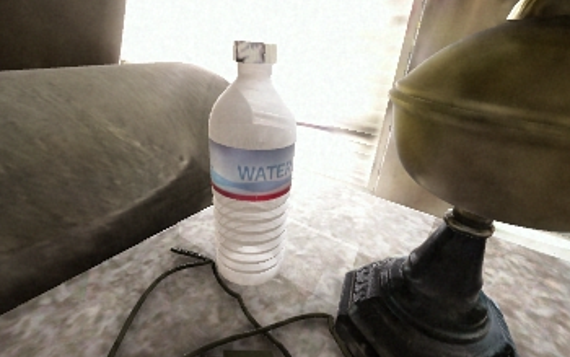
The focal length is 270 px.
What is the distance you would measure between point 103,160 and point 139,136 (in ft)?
0.149

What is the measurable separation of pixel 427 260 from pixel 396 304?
3.8cm

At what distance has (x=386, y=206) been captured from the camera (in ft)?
1.297

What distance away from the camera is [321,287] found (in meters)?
0.242

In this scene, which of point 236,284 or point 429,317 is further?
point 236,284

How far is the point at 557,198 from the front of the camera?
0.314 feet

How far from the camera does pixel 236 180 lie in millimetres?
189

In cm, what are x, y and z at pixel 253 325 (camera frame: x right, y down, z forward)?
(-2.5, 11.6, 19.8)

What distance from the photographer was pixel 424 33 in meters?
0.394

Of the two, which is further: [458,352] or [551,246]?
[551,246]

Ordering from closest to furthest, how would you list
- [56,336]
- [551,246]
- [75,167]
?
[56,336] → [75,167] → [551,246]

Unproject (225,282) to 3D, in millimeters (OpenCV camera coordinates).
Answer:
(-54, 98, 238)

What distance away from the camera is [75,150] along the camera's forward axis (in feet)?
0.791

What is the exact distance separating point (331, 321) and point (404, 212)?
0.763ft

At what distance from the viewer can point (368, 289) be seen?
8.02 inches

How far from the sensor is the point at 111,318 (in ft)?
0.642

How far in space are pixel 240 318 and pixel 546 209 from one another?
0.198m

